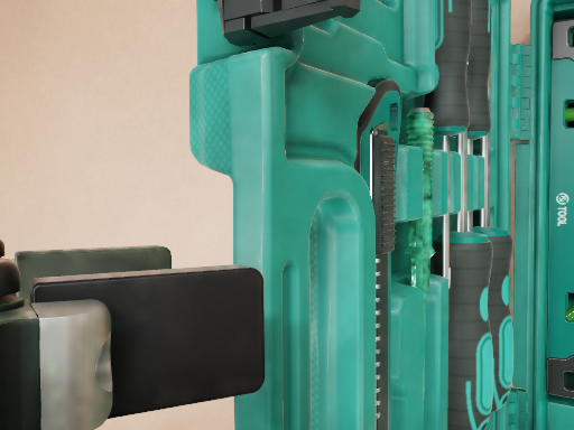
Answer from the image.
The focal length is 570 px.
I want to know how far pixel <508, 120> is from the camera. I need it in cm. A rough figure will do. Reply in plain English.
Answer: As far as I can tell, pixel <508, 120> is 34 cm from the camera.
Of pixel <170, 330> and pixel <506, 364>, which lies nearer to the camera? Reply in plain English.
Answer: Between pixel <170, 330> and pixel <506, 364>, the lens is nearest to pixel <170, 330>.
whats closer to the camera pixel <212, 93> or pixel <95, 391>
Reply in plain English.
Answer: In the comparison between pixel <212, 93> and pixel <95, 391>, the closer to the camera is pixel <95, 391>.
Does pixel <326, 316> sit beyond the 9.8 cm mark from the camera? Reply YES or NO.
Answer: YES
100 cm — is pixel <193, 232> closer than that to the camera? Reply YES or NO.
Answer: YES
